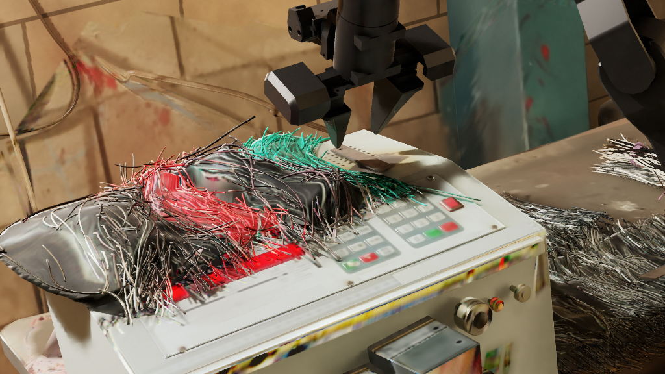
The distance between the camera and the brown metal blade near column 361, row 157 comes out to one hundred eight centimetres.
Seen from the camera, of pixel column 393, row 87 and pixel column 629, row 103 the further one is pixel column 393, row 87.
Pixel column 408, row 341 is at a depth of eighty-six centimetres.
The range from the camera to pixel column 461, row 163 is two hundred thirty-eight centimetres.
